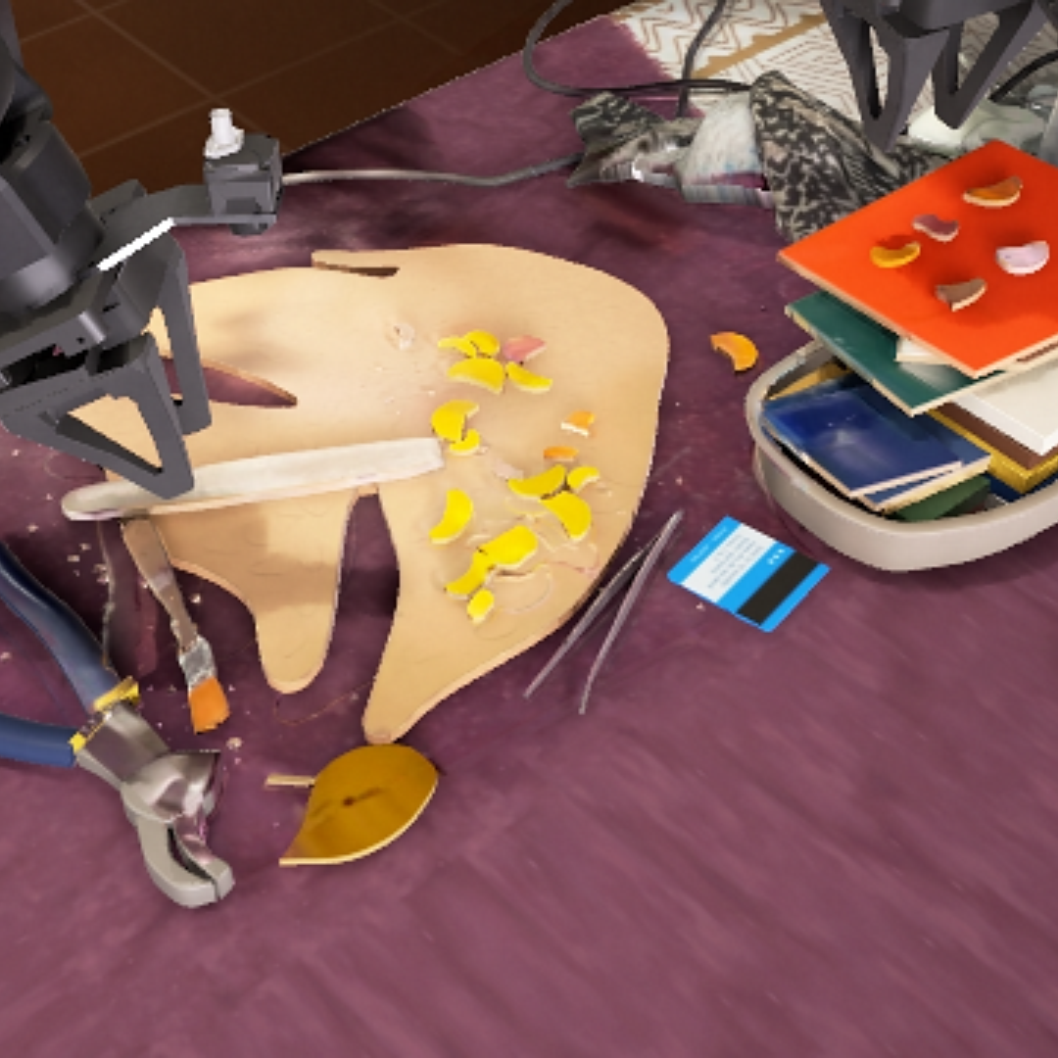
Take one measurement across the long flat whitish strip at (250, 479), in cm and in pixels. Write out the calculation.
Actual size: about 17.8 cm
Opposite edges: (61, 506), (440, 454)
Size in the image = sqrt((440 - 61)^2 + (506 - 454)^2) = 383 px
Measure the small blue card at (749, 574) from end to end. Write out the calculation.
Actual size: about 5.3 cm
Opposite edges: (693, 547), (798, 599)
Size in the image = sqrt((798 - 693)^2 + (599 - 547)^2) = 117 px
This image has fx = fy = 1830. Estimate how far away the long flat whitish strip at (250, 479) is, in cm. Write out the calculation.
Distance from the camera = focal length * actual size / size in the image = 1830 * 17.8 / 383 = 85.0 cm
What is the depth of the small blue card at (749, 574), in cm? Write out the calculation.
Distance from the camera = focal length * actual size / size in the image = 1830 * 5.3 / 117 = 82.9 cm
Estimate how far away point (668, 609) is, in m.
0.799
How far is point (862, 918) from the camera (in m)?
0.682
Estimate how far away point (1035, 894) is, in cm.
68.6
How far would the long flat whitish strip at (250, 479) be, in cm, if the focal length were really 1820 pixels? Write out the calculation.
Distance from the camera = focal length * actual size / size in the image = 1820 * 17.8 / 383 = 84.6 cm
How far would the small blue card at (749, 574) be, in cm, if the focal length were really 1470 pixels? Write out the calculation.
Distance from the camera = focal length * actual size / size in the image = 1470 * 5.3 / 117 = 66.6 cm
